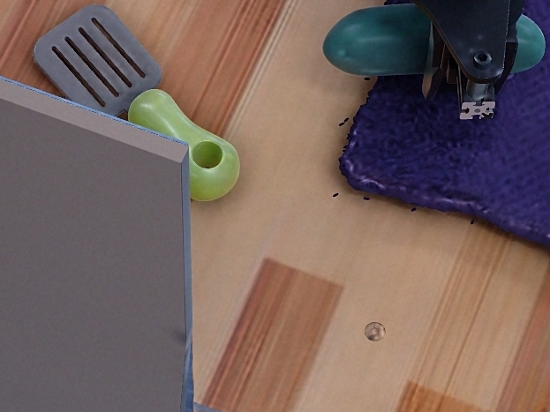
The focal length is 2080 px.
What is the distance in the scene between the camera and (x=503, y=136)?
0.715 metres

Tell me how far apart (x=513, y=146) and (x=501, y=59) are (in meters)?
0.085

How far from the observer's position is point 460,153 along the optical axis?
711 millimetres

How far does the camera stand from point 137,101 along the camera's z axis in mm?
715

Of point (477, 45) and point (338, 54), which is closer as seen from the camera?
point (477, 45)

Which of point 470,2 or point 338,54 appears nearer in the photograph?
point 470,2

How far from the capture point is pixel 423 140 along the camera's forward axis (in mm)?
713

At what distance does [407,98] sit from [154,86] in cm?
8.9

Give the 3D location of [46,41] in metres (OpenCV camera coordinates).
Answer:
(-0.081, -0.058, 0.735)

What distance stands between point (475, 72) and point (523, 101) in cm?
9.6

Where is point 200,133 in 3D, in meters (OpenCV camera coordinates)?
(-0.025, -0.025, 0.708)

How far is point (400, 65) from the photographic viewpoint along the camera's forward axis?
0.696 meters

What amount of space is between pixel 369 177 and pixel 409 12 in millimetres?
57

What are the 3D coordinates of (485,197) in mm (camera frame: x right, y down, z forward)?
(71, -3, 704)

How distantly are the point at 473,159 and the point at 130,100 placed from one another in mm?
122

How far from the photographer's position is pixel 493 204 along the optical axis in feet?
2.305

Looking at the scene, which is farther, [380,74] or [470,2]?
[380,74]

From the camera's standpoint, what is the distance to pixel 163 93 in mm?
718

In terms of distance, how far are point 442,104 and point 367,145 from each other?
0.031 meters

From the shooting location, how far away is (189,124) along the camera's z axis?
711 millimetres

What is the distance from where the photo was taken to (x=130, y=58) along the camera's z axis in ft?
2.420
